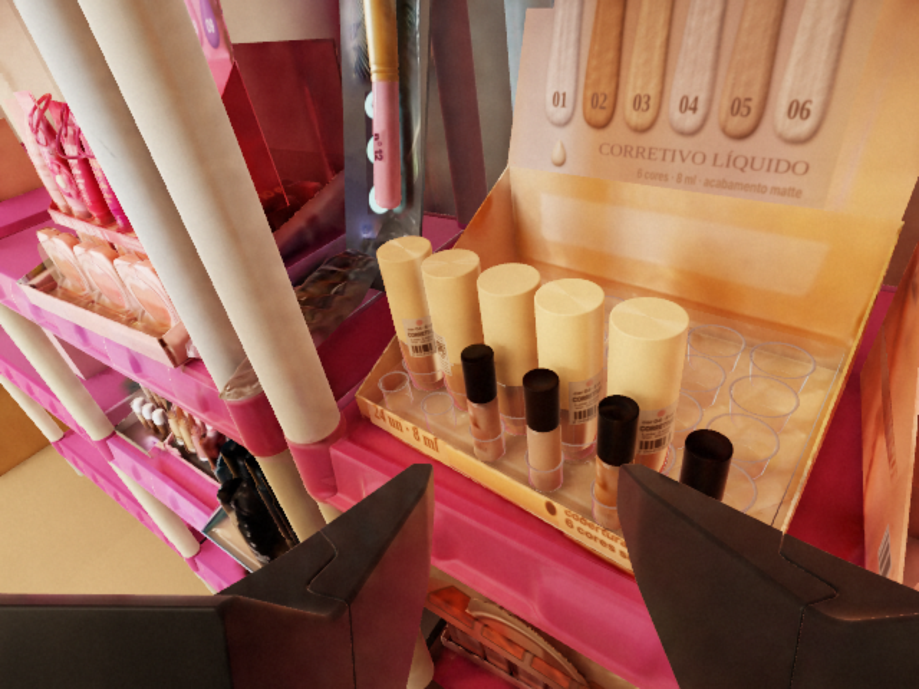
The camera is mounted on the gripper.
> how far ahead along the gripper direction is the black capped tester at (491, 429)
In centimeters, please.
13.8 centimeters
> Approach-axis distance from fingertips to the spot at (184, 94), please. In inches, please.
4.1 inches
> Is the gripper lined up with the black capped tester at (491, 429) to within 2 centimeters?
No
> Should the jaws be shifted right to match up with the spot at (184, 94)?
No
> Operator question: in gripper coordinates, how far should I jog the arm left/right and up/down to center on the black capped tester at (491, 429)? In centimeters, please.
Left by 0.1 centimeters, down by 4.7 centimeters
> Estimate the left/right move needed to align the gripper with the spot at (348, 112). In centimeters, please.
Left by 10.4 centimeters
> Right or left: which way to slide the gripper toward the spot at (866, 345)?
Right
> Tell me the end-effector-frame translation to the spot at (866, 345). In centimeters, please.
Right by 20.7 centimeters, down by 2.0 centimeters, forward by 19.7 centimeters
